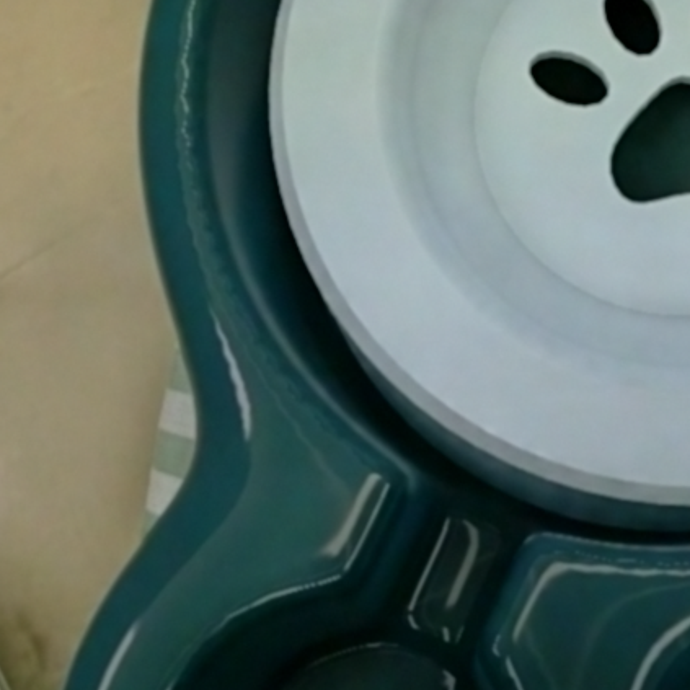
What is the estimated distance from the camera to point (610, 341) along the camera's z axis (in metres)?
0.148

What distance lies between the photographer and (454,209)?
0.153 metres

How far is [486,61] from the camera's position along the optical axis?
16.0cm

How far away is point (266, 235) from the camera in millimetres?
171

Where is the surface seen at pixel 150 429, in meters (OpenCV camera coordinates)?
(-0.045, 0.020, 0.328)

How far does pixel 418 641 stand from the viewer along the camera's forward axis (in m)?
0.162

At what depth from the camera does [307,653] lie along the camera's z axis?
163 millimetres

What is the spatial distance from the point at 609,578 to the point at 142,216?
8.81 inches

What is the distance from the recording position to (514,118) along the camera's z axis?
0.158 m

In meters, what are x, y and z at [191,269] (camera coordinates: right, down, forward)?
(-0.016, -0.007, 0.147)

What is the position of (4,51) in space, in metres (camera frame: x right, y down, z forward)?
(-0.081, -0.070, 0.352)

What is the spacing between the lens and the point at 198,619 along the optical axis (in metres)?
0.138

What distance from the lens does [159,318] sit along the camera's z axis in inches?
13.11
